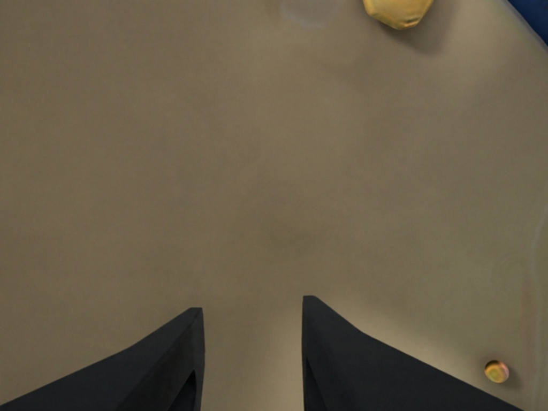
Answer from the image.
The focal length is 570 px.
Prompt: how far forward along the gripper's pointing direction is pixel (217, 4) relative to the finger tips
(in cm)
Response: Roughly 5cm.

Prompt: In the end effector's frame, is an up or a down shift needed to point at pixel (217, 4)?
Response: Up.

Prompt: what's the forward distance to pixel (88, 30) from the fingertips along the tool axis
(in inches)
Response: Roughly 2in.

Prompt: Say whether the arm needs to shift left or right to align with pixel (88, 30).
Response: Left.

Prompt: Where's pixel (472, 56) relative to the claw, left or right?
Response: Right.

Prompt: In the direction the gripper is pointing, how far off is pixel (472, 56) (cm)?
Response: Roughly 4cm.

